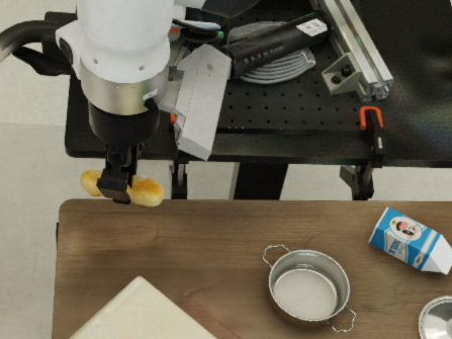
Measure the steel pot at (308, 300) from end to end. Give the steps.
True span ≈ 10.0 cm
Endpoints: (267, 281), (348, 295)
Apparent span = sqrt((348 - 267)^2 + (295 - 281)^2) = 82 px
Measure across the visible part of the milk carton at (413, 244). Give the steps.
True span ≈ 5.2 cm
Endpoints: (405, 262), (424, 225)
Apparent span = sqrt((424 - 405)^2 + (262 - 225)^2) = 42 px
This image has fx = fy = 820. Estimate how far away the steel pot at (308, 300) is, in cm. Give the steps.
Depth = focal length * true span / apparent span = 820 * 10.0 / 82 = 100.0 cm
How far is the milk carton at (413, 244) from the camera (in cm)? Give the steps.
Depth = focal length * true span / apparent span = 820 * 5.2 / 42 = 101.5 cm
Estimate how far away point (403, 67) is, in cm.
123.8
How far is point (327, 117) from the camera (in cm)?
115.6
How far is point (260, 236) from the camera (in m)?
1.061
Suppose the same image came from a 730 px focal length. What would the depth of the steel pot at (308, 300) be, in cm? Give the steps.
Depth = focal length * true span / apparent span = 730 * 10.0 / 82 = 89.0 cm
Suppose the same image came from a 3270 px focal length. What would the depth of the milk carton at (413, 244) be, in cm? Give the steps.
Depth = focal length * true span / apparent span = 3270 * 5.2 / 42 = 404.9 cm
